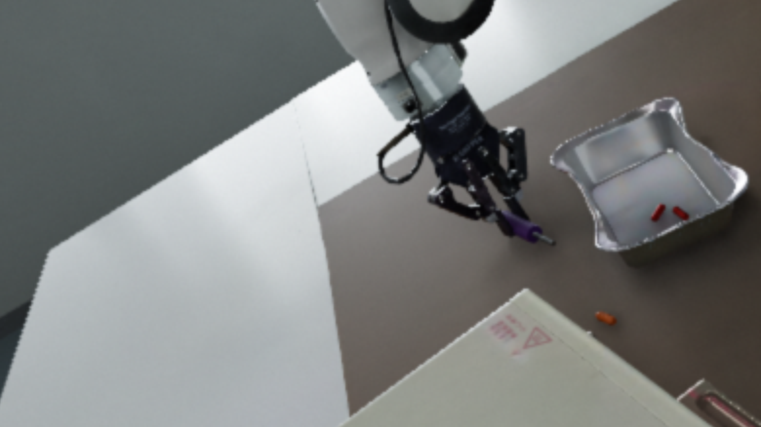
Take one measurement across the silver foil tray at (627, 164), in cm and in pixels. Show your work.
Physical size ≈ 13.3 cm
Edge pixels: (591, 212), (712, 152)
Apparent size = √((712 - 591)² + (212 - 152)²) = 135 px
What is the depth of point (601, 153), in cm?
96.3
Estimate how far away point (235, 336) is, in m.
1.125
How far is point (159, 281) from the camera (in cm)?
136.1
